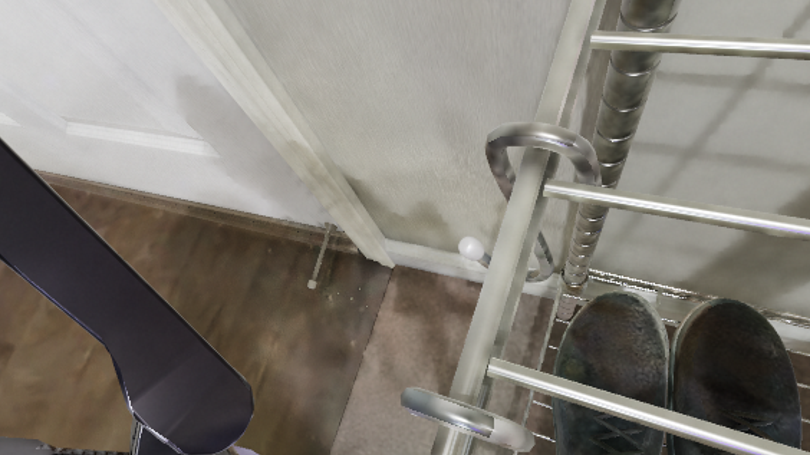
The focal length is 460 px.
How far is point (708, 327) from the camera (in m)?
0.400
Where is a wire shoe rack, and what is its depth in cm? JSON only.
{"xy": [504, 286], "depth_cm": 7.1}
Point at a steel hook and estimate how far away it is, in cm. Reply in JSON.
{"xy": [470, 425], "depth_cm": 6.1}
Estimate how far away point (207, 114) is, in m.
0.492
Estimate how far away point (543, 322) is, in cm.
63.8
